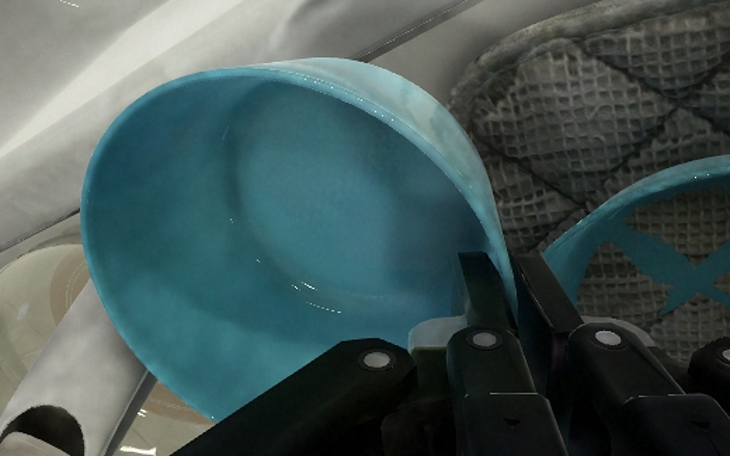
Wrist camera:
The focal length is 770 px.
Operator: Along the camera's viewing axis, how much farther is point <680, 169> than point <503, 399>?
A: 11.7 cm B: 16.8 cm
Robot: A
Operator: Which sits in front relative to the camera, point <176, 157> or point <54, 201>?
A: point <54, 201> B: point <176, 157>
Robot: B
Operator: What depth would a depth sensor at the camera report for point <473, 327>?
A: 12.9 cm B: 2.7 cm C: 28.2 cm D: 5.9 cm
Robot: A
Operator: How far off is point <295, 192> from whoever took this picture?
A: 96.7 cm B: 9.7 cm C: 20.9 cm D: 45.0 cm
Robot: C
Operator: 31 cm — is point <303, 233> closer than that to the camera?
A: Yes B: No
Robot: A
